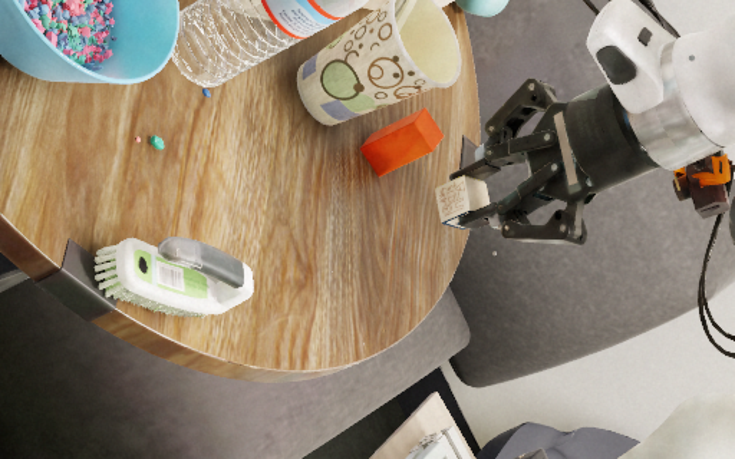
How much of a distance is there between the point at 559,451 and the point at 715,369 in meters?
0.270

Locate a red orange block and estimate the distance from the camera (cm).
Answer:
[405,139], 163.4 cm

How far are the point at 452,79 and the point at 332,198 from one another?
0.444 ft

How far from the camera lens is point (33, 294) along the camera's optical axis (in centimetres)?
247.9

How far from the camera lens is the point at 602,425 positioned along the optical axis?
3.176 meters

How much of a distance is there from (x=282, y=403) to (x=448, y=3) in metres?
0.883

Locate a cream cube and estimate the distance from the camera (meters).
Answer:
(471, 197), 1.571 meters

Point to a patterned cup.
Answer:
[415, 56]

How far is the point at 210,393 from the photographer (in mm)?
2443

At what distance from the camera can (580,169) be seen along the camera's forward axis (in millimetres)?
1507

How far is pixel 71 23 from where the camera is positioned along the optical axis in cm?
139.1

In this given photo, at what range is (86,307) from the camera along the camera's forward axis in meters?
1.350

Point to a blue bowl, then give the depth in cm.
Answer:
(144, 29), 141.3 cm

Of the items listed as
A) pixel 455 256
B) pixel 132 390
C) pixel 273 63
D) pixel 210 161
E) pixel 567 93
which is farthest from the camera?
pixel 567 93

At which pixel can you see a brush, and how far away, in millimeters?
[208,284], 1392 millimeters

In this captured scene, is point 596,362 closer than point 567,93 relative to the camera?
No

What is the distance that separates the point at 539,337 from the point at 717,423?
1265 millimetres

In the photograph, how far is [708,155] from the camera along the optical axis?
1.467 metres

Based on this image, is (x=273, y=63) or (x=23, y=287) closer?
(x=273, y=63)

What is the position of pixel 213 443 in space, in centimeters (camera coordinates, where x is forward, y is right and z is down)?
(243.1, -18.8, 26.1)

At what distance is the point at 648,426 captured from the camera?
313.6 centimetres

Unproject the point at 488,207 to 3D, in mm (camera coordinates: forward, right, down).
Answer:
(1556, 94, -17)
